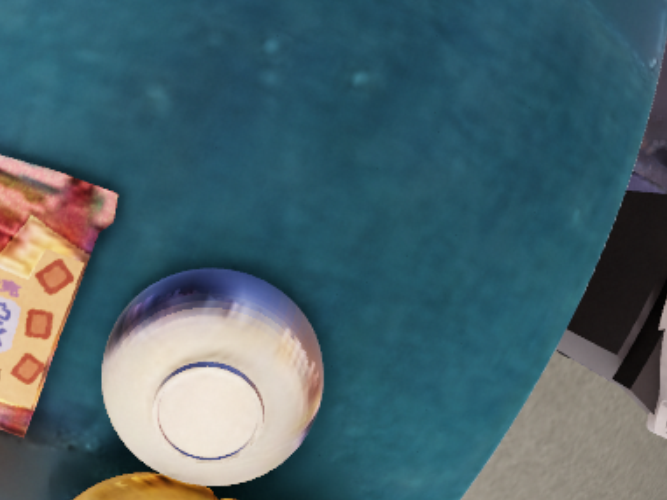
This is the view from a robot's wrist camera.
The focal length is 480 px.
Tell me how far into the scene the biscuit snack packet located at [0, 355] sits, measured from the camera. Approx. 206 mm.
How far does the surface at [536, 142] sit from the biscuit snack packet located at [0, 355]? Approx. 330 mm.
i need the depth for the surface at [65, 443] Approx. 236 mm.
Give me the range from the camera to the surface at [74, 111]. Approx. 216 mm.
